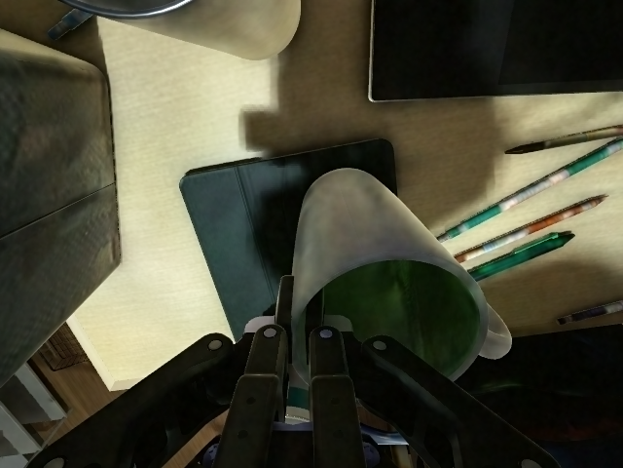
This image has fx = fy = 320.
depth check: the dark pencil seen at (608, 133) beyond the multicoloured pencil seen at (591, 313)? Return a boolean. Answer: false
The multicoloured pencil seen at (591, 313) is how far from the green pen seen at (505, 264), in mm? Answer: 124
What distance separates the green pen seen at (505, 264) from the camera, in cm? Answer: 31.4
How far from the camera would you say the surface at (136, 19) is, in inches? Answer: 3.2
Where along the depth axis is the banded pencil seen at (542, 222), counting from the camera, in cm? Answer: 30.0
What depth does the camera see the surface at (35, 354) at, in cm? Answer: 143.0
